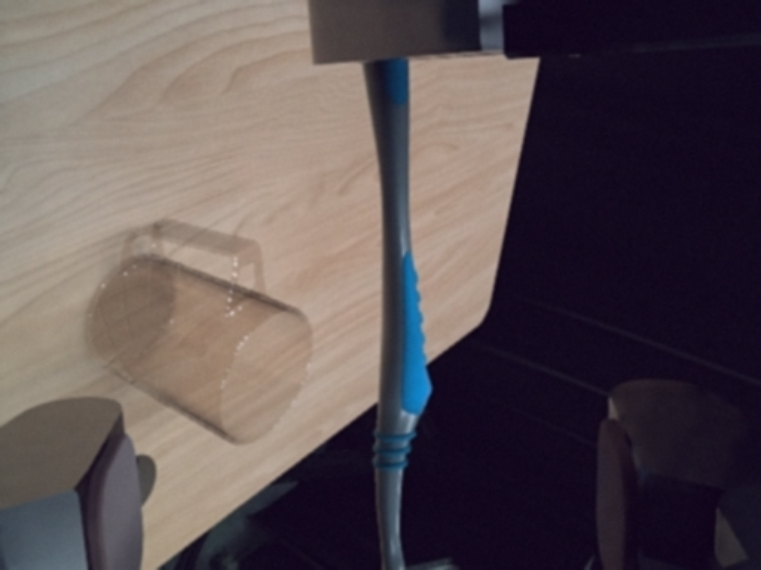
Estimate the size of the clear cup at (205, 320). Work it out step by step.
Real span ≈ 11.9 cm
Edge pixels: (114, 268), (304, 377)
Apparent span = √((304 − 114)² + (377 − 268)²) = 219 px
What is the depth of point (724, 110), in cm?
171.4
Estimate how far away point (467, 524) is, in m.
2.03
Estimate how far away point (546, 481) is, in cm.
203.3
